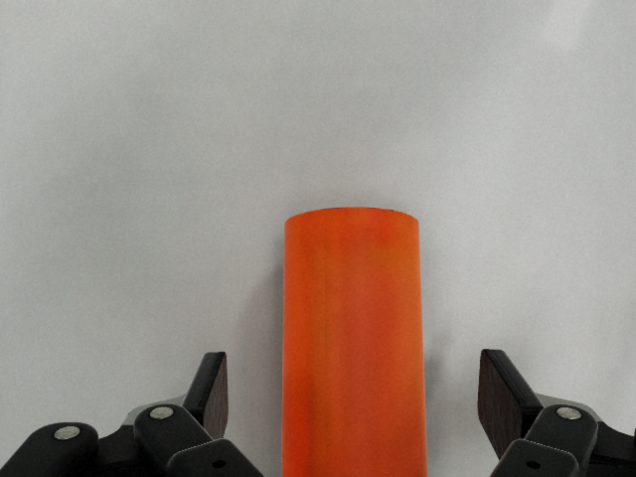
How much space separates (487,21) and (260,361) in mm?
162

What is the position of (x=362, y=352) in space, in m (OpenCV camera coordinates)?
(0.013, 0.033, 0.181)

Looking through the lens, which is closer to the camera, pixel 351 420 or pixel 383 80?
pixel 351 420

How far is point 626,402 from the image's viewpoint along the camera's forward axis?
222mm

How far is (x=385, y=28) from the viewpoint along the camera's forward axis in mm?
253

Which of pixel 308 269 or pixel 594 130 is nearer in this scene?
pixel 308 269

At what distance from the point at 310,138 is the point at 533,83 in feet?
0.300

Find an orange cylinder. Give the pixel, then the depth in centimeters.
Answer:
(350, 333), 18.2 centimeters

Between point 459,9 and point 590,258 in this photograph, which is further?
point 459,9

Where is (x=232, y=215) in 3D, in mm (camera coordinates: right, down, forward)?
(-32, -9, 236)

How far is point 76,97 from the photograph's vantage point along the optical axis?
246 millimetres

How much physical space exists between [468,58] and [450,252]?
0.080 m

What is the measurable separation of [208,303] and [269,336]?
0.026 meters

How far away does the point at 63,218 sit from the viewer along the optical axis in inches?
9.28

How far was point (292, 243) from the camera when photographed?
7.81 inches

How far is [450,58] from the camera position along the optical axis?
0.251 metres

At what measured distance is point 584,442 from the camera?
124 mm

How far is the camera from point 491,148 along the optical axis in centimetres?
24.3
